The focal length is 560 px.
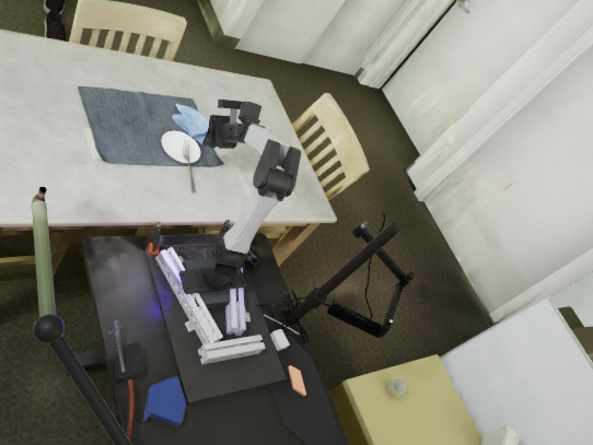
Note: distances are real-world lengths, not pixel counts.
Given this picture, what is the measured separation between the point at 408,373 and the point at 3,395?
57.74 inches

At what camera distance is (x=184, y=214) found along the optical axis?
1.711 m

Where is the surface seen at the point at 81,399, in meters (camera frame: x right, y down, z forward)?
(-0.754, 0.618, 1.989)

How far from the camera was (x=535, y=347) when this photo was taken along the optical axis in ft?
7.650

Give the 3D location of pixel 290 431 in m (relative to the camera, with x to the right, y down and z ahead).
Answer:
(-0.016, 0.550, 1.507)

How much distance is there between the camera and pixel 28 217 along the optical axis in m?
1.429

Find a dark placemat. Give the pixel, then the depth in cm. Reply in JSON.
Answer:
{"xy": [128, 129], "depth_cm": 178.8}

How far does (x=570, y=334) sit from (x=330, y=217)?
107.3 centimetres

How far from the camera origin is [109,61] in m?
1.932

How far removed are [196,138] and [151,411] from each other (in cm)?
96.0

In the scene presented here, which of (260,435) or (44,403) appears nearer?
(260,435)

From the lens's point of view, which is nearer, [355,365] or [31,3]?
[355,365]

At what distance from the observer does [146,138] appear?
1.808 metres

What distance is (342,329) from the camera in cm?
284.8

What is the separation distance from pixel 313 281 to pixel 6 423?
1.543 meters

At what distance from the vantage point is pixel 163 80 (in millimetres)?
2030

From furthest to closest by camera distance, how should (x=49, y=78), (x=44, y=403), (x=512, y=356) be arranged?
(x=512, y=356)
(x=44, y=403)
(x=49, y=78)

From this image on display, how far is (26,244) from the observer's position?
2.204 m
